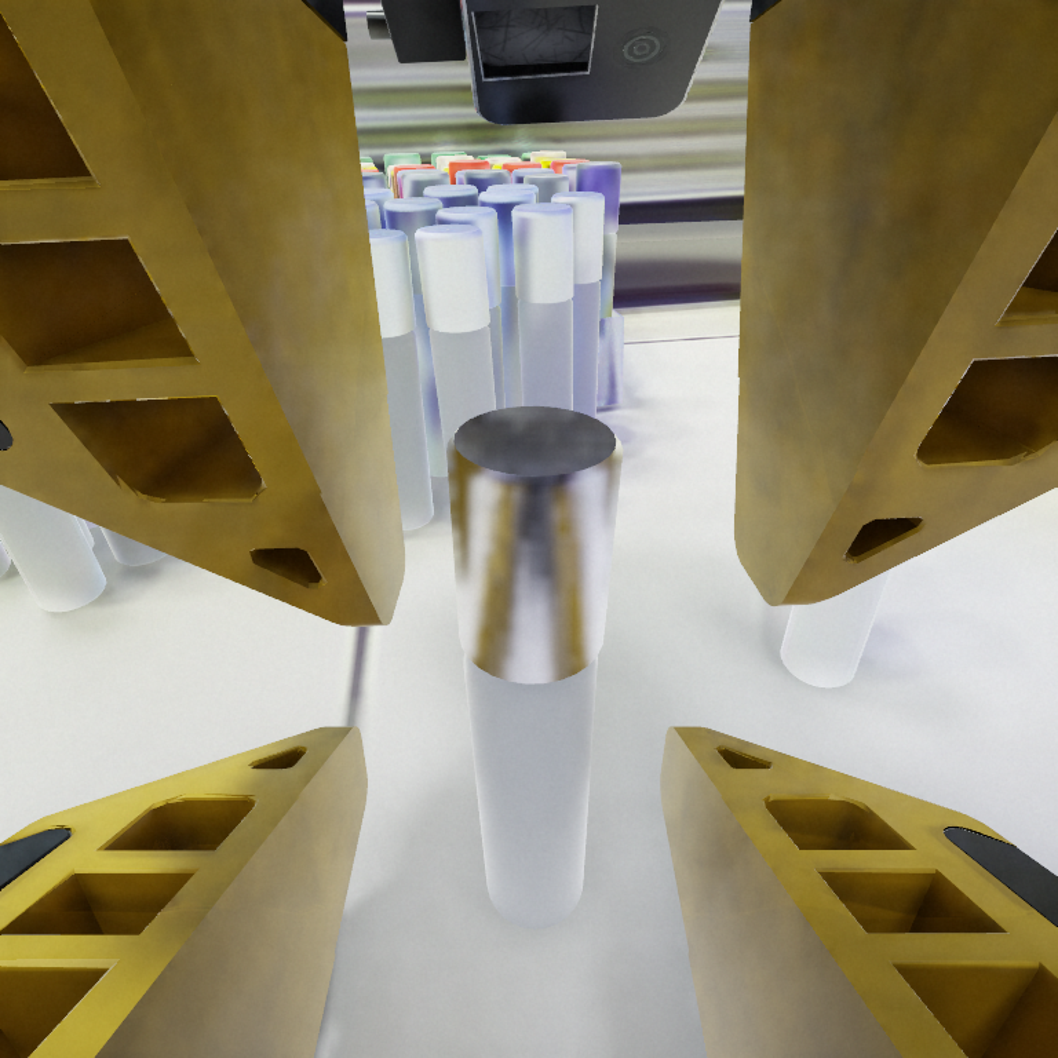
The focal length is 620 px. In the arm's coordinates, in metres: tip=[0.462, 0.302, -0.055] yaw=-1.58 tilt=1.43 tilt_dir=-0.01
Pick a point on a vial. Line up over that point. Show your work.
Vial: at (469, 305)
Going straight down, the gripper lands at: (518, 841)
Gap right in the image ≈ -0.011 m
Gap up in the image ≈ 0.098 m
Image right, in the arm's axes = (cos(yaw), sin(yaw)) = (cos(-1.58), sin(-1.58)) = (-0.009, -1.000)
Image up, in the arm's axes = (-sin(yaw), cos(yaw)) = (1.000, -0.009)
Move = gap right × image right + gap up × image up = -0.011 × (-0.009, -1.000) + 0.098 × (1.000, -0.009) = (0.098, 0.010) m
New position = tip + move = (0.462, 0.302) + (0.098, 0.010) = (0.560, 0.312) m
Distance to move = √(0.098² + 0.010²) = 0.099 m
Lined up before the move (within 0.02 m)? 0.099 ≥ 0.02, so no
